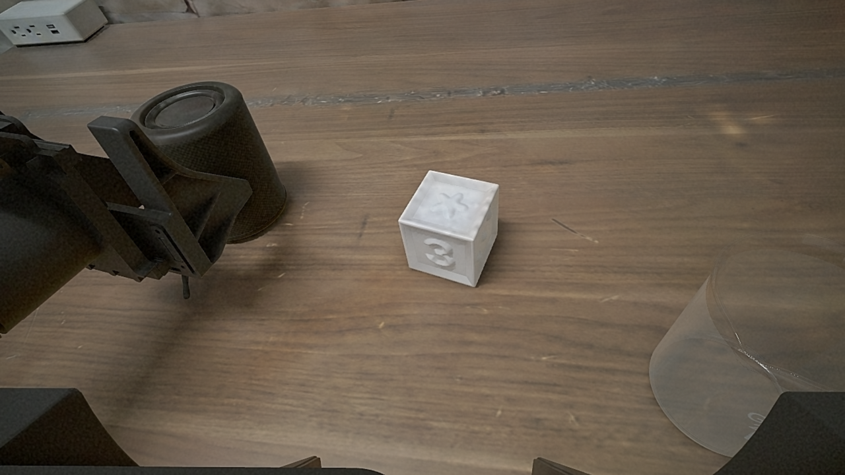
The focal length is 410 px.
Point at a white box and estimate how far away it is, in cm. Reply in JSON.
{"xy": [437, 247], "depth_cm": 27.3}
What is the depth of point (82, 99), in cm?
54.6
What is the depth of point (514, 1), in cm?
58.8
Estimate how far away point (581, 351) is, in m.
0.25
